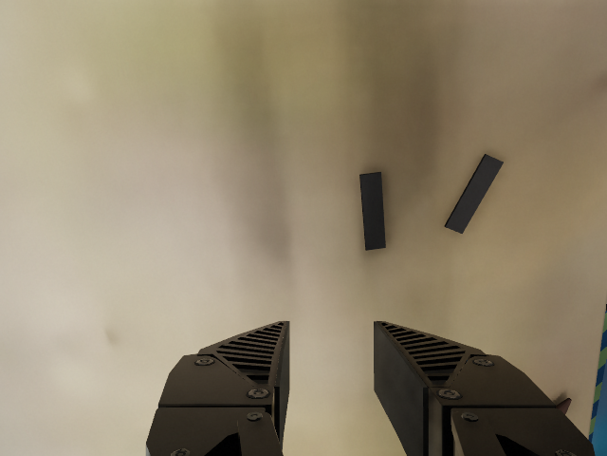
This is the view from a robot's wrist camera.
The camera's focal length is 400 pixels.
**Question:** Please tell me the depth of the black strip located at (376, 201) as seen from the camera. In inches, please. Roughly is fine.
**Answer:** The range from the camera to the black strip located at (376, 201) is 7 inches.

**Question:** What distance separates the spot at pixel (267, 433) from the black strip located at (376, 201)? In inches, please. Roughly is fine.
**Answer:** Measured in 3D, the distance from the spot at pixel (267, 433) to the black strip located at (376, 201) is 5 inches.

**Question:** camera to the spot at pixel (267, 433) distance pls
In inches, please. Roughly is fine.
**Answer:** The image puts the spot at pixel (267, 433) at a depth of 3 inches.

**Question:** What's the distance to the spot at pixel (445, 424) from the camera position? In inches, please. Roughly is fine.
**Answer:** The depth at the spot at pixel (445, 424) is 3 inches.

**Question:** How distant is the spot at pixel (445, 424) from the spot at pixel (519, 376)? In inches, please. Roughly is fine.
**Answer:** The spot at pixel (519, 376) and the spot at pixel (445, 424) sit about 1 inch from each other.

**Question:** Where along the depth axis is the spot at pixel (519, 376), counting from the camera? In inches, please. Roughly is fine.
**Answer:** The depth of the spot at pixel (519, 376) is 4 inches.

**Question:** Any idea how far the spot at pixel (535, 405) is from the spot at pixel (158, 445)? In inches, please. Roughly is fine.
**Answer:** Measured in 3D, the distance from the spot at pixel (535, 405) to the spot at pixel (158, 445) is 3 inches.

